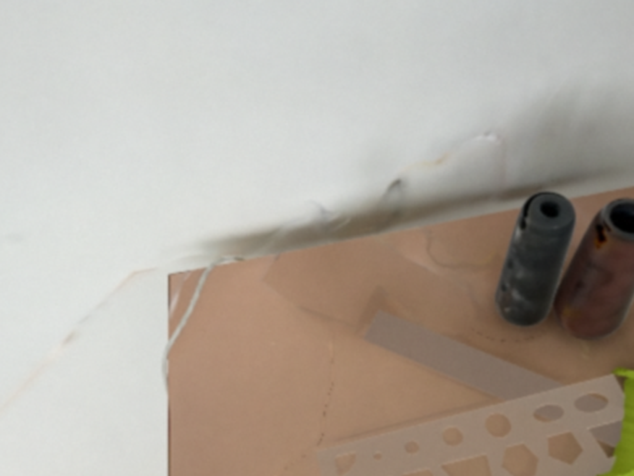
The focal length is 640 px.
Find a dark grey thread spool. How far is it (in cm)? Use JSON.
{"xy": [536, 250], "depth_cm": 39.5}
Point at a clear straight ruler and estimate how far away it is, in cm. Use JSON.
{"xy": [477, 373], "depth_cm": 45.2}
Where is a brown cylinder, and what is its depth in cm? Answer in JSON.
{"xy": [623, 225], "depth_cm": 40.7}
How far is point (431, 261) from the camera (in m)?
0.513
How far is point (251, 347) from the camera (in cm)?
48.0
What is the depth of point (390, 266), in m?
0.514
